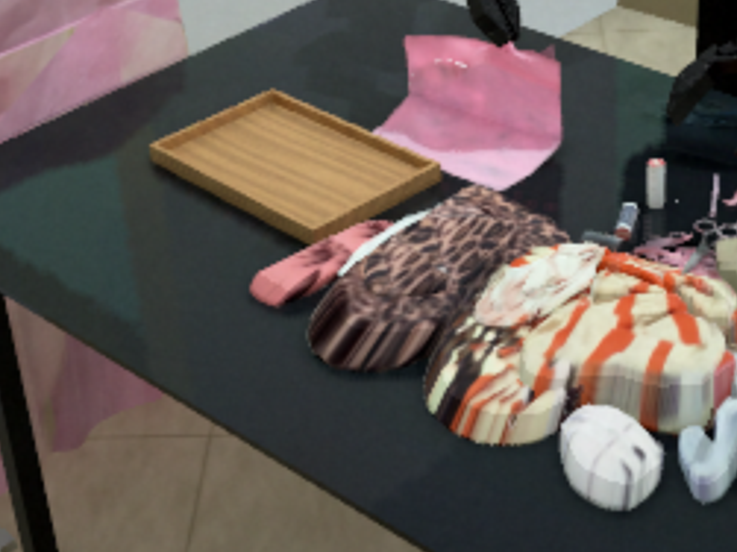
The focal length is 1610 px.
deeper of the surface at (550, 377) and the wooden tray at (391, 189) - the wooden tray at (391, 189)
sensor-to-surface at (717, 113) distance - 7ft
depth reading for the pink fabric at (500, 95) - 7ft
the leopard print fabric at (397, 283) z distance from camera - 6ft
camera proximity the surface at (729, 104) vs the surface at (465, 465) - the surface at (465, 465)
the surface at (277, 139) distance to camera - 7ft
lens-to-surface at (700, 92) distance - 6ft
